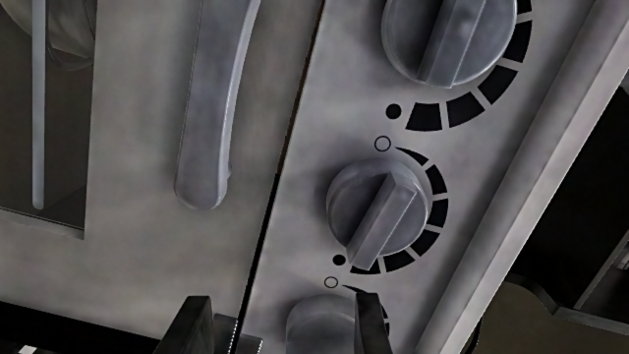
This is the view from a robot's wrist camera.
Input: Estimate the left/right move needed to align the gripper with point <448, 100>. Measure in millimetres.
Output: right by 61
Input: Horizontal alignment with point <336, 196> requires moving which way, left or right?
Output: right
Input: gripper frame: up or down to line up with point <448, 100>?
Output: up
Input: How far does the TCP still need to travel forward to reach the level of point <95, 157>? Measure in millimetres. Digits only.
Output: 46
